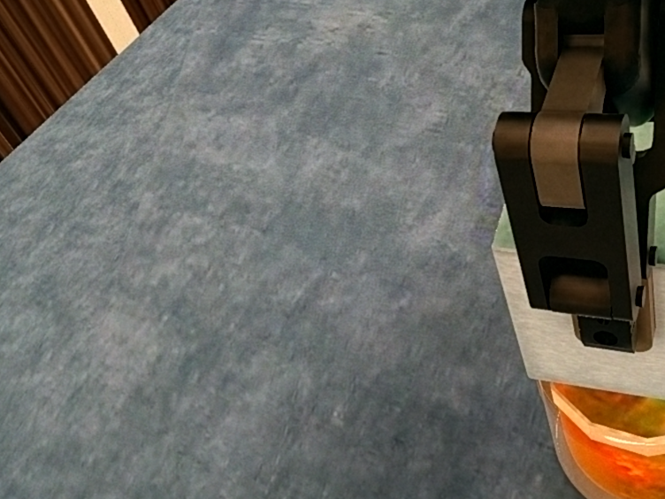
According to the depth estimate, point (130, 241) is 0.541 m from the camera.
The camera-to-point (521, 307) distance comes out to 0.252 m.
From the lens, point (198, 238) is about 0.522 m away.
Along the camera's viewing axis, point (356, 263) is 0.464 m out.
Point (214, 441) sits 0.413 m from the camera.
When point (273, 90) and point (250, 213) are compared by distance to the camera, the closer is point (250, 213).
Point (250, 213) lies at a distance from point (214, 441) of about 0.161 m.
